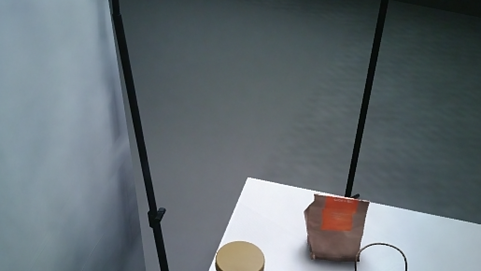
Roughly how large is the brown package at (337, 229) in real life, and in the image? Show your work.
True size ≈ 12.3 cm
Opposite edges: (306, 225), (363, 233)
Apparent size = √((363 − 306)² + (233 − 225)²) = 58 px
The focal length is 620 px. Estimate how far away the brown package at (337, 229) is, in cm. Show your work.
Depth = focal length × true size / apparent size = 620 × 12.3 / 58 = 131.5 cm
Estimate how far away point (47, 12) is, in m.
1.04
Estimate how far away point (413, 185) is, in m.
2.77
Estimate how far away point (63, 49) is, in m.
1.11
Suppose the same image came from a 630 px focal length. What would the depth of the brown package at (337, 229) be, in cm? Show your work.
Depth = focal length × true size / apparent size = 630 × 12.3 / 58 = 133.6 cm
